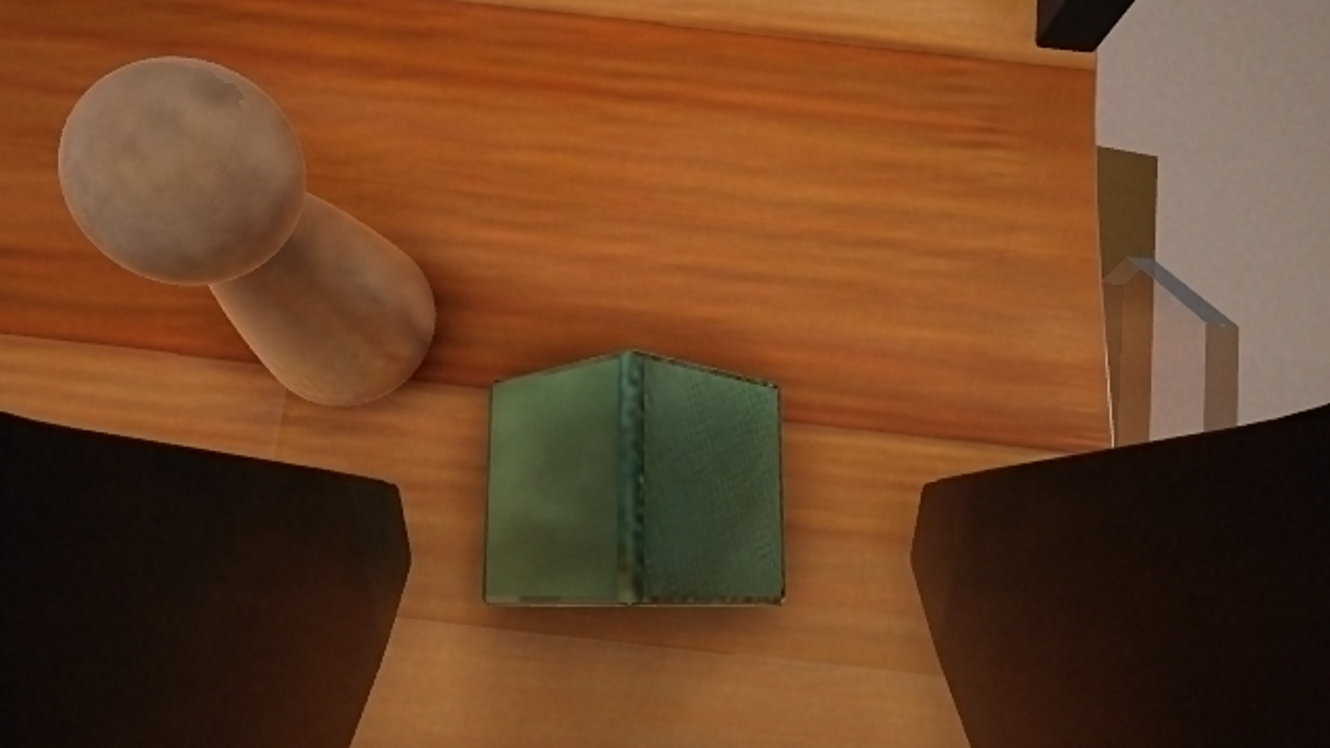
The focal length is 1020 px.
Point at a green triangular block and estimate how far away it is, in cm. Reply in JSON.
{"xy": [591, 516], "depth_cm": 12.1}
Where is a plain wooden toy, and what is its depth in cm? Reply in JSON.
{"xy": [227, 171], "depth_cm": 8.6}
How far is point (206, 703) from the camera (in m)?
0.07
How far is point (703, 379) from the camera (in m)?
0.13
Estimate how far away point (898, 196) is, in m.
0.15
